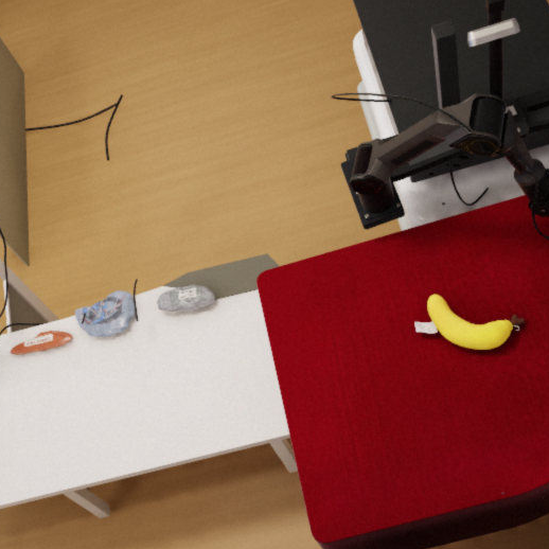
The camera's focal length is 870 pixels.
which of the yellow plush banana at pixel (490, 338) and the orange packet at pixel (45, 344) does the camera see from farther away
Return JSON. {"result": "orange packet"}
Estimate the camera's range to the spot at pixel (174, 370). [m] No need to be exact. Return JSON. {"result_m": 2.3}
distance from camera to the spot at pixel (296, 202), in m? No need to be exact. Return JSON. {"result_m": 2.9}
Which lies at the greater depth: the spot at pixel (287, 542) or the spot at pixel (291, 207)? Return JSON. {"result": "spot at pixel (291, 207)"}
